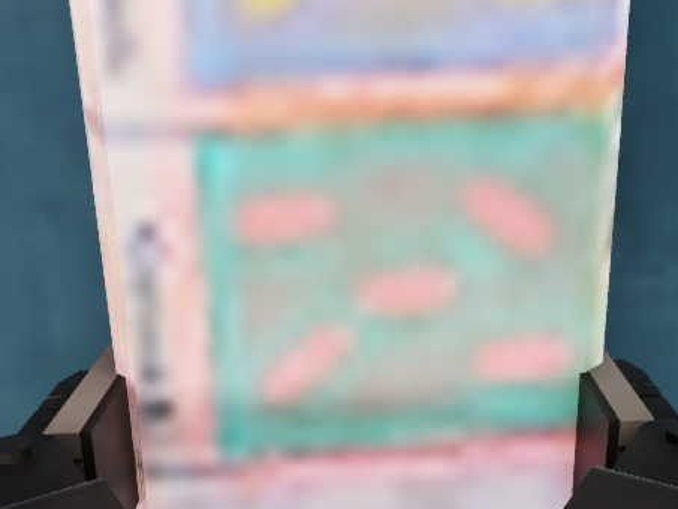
The range from the camera to pixel (544,33) is 118 mm.
The straight-line distance between pixel (544,33) and pixel (484,493) is 73 mm.
Measured from the camera, pixel (156,434) is 134 mm away.
Along the camera's viewing axis, pixel (677,2) is 175 mm out.
